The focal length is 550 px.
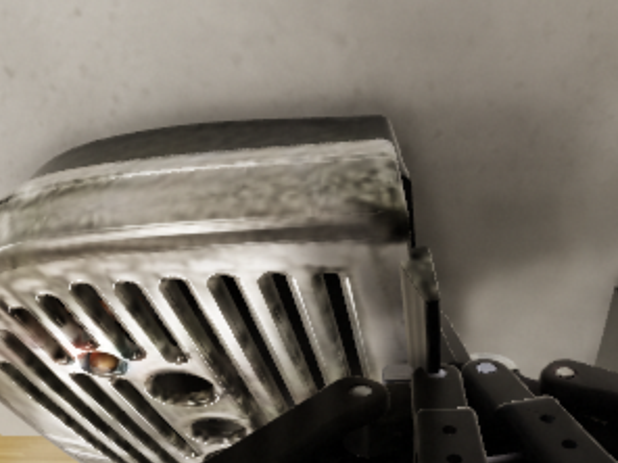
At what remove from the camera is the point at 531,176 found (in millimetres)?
152

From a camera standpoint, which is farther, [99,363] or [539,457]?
[99,363]

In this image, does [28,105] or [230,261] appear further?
[28,105]

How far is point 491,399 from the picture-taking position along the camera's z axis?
10.9 cm

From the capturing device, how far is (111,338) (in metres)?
0.132

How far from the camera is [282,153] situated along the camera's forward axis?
116 mm

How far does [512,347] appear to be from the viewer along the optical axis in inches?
8.66

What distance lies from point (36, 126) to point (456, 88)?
0.363 ft

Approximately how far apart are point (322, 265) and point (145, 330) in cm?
4.9

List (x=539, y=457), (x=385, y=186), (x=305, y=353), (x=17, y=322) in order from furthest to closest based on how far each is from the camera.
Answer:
(x=305, y=353), (x=17, y=322), (x=385, y=186), (x=539, y=457)

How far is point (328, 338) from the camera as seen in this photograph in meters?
0.131

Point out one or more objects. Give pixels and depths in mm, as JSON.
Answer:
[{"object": "drip tray grid", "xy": [124, 447], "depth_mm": 185}]

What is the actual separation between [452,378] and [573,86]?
0.264 ft

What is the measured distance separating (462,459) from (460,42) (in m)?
0.091

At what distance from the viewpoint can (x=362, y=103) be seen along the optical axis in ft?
0.441

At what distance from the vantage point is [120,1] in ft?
0.370

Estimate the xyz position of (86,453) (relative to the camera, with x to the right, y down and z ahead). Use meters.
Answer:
(-0.086, 0.084, 0.189)

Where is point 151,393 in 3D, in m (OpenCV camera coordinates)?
(-0.046, 0.047, 0.153)
